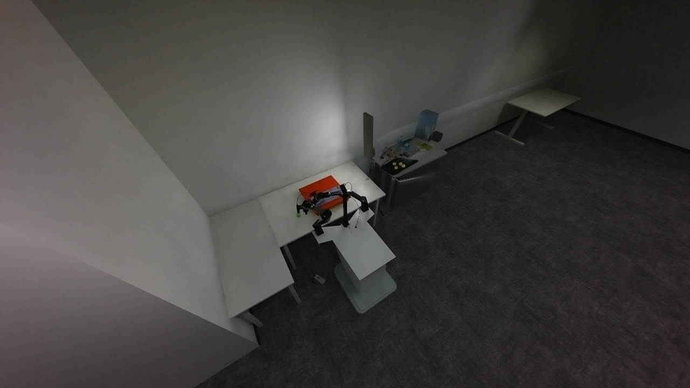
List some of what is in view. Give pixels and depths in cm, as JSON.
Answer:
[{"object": "tray", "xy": [392, 170], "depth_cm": 292.7}]

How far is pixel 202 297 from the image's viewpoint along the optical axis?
4.717 ft

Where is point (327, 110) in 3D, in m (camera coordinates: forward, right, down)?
(2.331, -0.197, -0.940)

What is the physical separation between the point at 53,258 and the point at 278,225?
1.650m

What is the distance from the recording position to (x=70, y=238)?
2.346 ft

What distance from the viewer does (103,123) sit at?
1.194 m

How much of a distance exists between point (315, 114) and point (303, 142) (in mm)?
347

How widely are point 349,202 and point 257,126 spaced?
1.282m

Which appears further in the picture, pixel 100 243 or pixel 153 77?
pixel 153 77

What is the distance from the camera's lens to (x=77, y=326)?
0.873 meters

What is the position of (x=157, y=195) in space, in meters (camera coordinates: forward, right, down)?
(1.441, -1.302, 0.009)

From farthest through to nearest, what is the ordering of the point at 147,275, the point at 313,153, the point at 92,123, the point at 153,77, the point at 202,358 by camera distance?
the point at 313,153 > the point at 202,358 > the point at 153,77 > the point at 92,123 > the point at 147,275

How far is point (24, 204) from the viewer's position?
624mm

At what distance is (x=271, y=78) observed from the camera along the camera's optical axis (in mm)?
1842

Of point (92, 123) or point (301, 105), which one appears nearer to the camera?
point (92, 123)

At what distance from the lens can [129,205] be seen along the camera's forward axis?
1099 millimetres

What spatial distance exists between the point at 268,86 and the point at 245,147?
2.114ft

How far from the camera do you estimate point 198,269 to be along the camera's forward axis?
1554 mm
